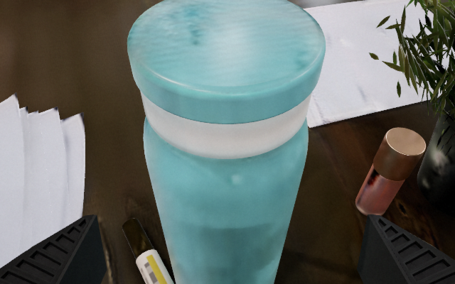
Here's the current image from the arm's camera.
[request] Find the gripper-frame vertical offset from the pointing axis to the marker. Report lengths in cm.
[reply] That's 8.9 cm down, gripper frame.
[request] I need to center on the pink lip gloss tube at <375, 187>. Shift left or right?
[reply] The pink lip gloss tube at <375, 187>? right.
[request] How far do I shift left or right to line up with point <311, 159>? Report lengths in cm.
[reply] Roughly 7.7 cm right.
[request] How far left or right should I steer the arm to line up with the green potted plant at <439, 159>? Report lengths in cm.
[reply] I'd say 16.0 cm right.
[request] pointing at point <340, 272>: required horizontal and vertical move
Report lengths in cm.
[reply] 8.1 cm right and 10.4 cm down to line up with point <340, 272>.
